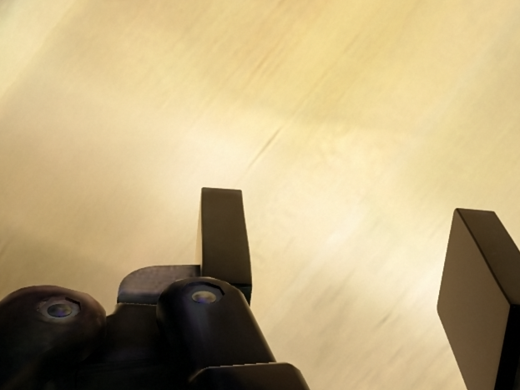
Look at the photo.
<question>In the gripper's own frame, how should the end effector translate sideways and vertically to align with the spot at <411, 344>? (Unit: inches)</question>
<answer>right: 1.5, then down: 3.2</answer>
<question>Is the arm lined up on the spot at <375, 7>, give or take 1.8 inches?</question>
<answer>yes</answer>
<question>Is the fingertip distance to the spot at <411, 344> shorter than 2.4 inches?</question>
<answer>no</answer>
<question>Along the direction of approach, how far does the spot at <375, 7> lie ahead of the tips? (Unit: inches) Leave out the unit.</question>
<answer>4.5</answer>
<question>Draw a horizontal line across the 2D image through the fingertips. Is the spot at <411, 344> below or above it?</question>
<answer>below</answer>
